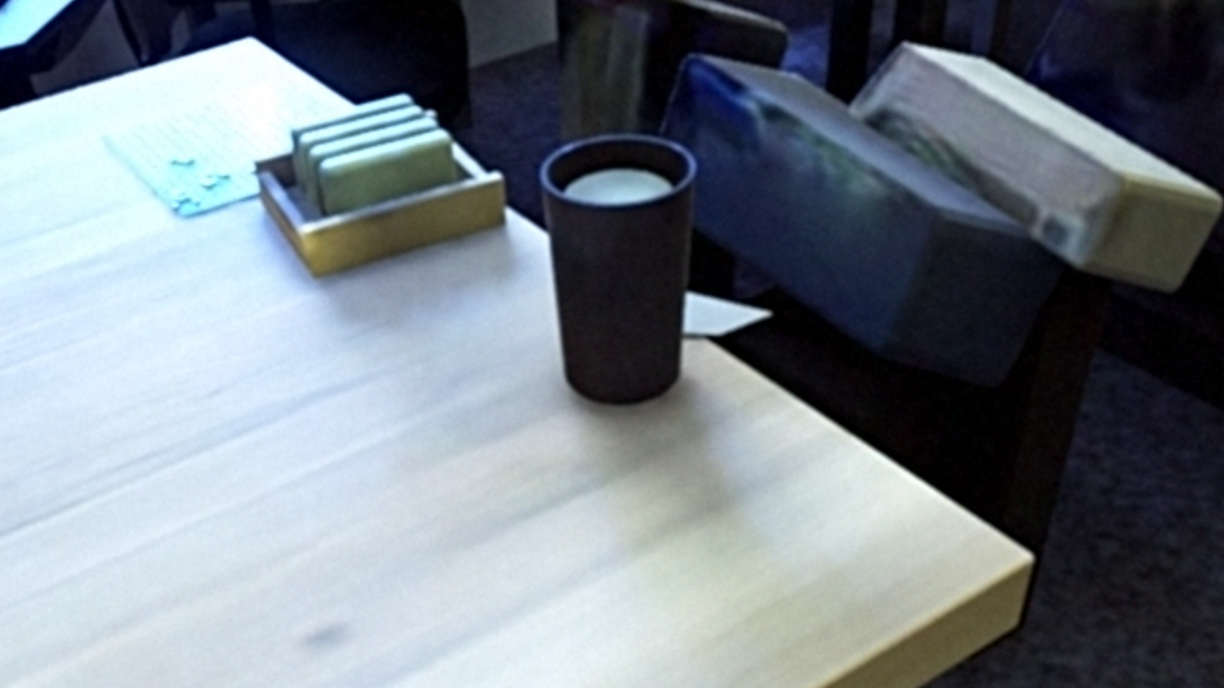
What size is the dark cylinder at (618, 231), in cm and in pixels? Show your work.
Real span ≈ 12.1 cm
Opposite edges: (618, 136), (618, 406)
Apparent span = 406 - 136 = 270 px
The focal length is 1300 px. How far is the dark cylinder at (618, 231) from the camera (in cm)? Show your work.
Depth = focal length · real span / apparent span = 1300 · 12.1 / 270 = 58.3 cm
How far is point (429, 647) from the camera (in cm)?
49.6
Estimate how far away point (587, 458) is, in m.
0.577
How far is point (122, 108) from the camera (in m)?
0.938
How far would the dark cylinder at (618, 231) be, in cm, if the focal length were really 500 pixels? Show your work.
Depth = focal length · real span / apparent span = 500 · 12.1 / 270 = 22.4 cm
